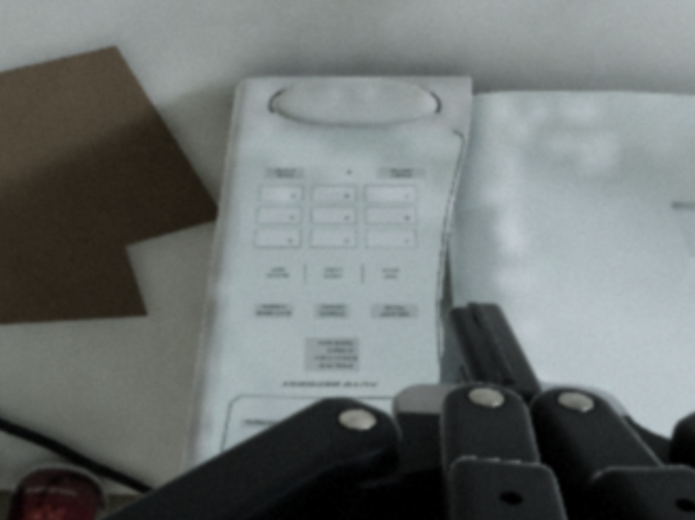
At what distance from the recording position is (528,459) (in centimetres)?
11.3

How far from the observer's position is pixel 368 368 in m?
0.273

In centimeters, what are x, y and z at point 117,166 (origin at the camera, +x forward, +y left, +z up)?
(43.8, 10.9, 4.4)

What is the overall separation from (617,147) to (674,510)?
27.5 cm

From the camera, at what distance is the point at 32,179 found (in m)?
0.443

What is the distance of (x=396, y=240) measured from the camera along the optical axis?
31.4 centimetres

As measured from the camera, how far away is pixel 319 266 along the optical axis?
1.000 feet

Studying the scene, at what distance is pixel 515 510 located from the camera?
0.096 meters

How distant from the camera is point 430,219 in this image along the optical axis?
1.057 ft

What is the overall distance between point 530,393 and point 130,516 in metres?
0.064

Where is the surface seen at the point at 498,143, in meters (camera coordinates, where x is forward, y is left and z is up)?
(0.359, -0.057, 0.044)

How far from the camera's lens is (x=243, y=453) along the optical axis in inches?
4.40

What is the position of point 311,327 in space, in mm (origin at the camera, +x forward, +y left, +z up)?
(285, 11, -21)

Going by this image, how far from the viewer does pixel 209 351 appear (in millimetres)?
279
